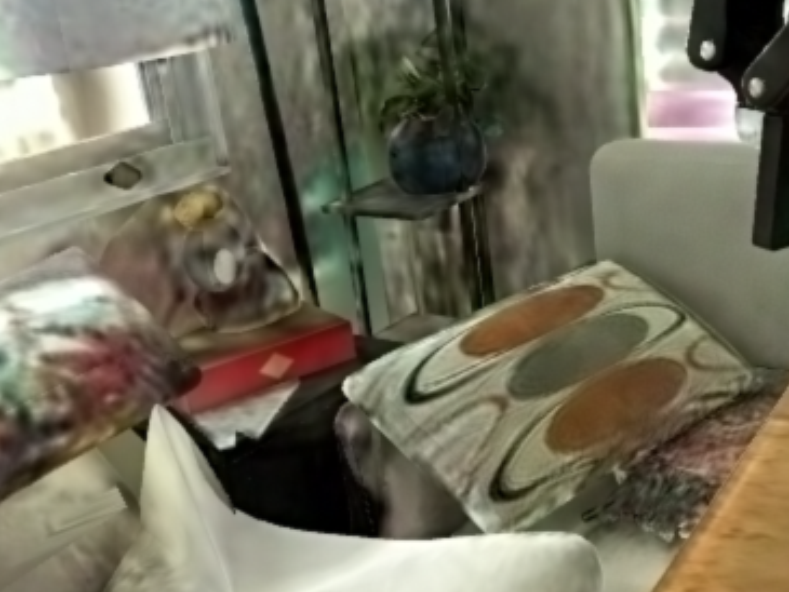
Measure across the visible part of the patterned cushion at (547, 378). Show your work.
True size: about 26.6 cm
Endpoints: (499, 301), (607, 475)
Apparent size = sqrt((607 - 499)^2 + (475 - 301)^2) = 205 px
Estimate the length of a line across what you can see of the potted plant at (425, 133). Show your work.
True size: about 20.7 cm
Endpoints: (380, 110), (486, 165)
Apparent size = sqrt((486 - 380)^2 + (165 - 110)^2) = 119 px
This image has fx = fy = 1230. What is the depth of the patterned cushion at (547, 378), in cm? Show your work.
Depth = focal length * true size / apparent size = 1230 * 26.6 / 205 = 159.6 cm
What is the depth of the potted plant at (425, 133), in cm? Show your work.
Depth = focal length * true size / apparent size = 1230 * 20.7 / 119 = 214.0 cm
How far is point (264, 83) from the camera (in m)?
1.75
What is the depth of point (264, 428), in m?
1.54
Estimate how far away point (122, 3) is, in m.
1.36
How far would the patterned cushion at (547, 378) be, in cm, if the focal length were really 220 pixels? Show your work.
Depth = focal length * true size / apparent size = 220 * 26.6 / 205 = 28.5 cm
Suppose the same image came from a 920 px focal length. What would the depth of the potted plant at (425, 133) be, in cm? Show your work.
Depth = focal length * true size / apparent size = 920 * 20.7 / 119 = 160.0 cm
